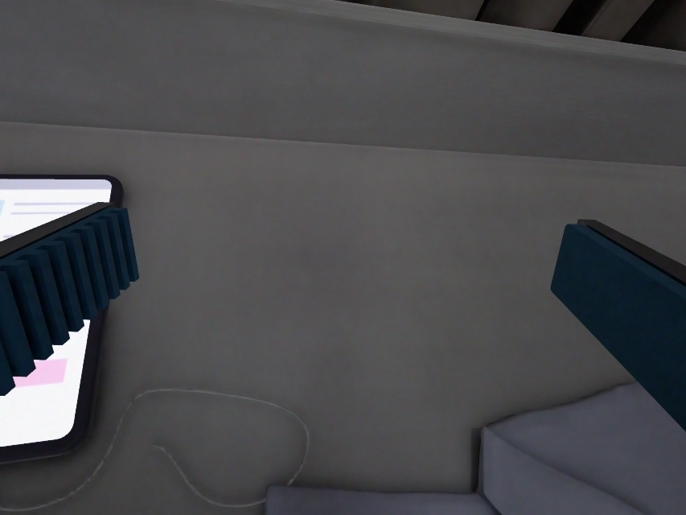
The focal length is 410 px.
By what amount is the spot at (420, 256) deeper than the spot at (117, 422)? Use centimetres. -> 8.3
By what amount is the spot at (323, 339) deeper than the spot at (630, 259)? Use centimetres. -> 16.0
By what amount is the spot at (595, 169) deeper than the spot at (403, 298)? Use centimetres. -> 10.7
By what amount is the spot at (471, 323) deeper than the white cable at (295, 415)? Use centimetres. -> 4.9
